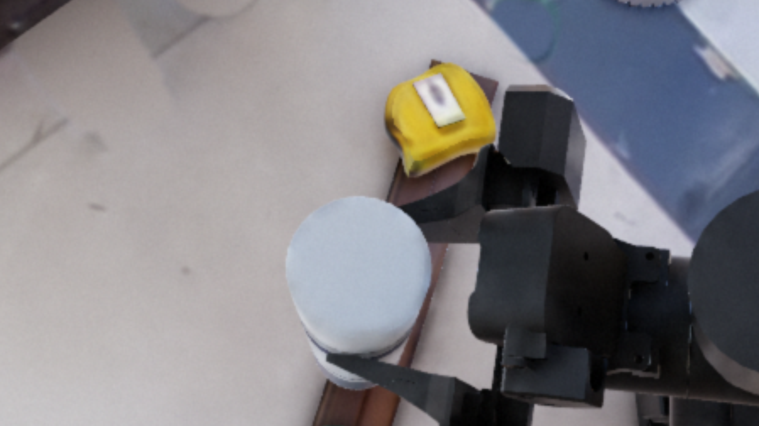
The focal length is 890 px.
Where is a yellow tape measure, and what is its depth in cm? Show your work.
Pixel: (445, 120)
Opposite edges: (390, 140), (484, 95)
Size in pixels = √((484 − 390)² + (140 − 95)²) = 104 px
Physical size ≈ 7.2 cm
Depth = focal length × physical size / size in pixels = 890 × 7.2 / 104 = 61.6 cm
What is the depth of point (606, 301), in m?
0.33
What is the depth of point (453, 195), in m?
0.39
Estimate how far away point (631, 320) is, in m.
0.34
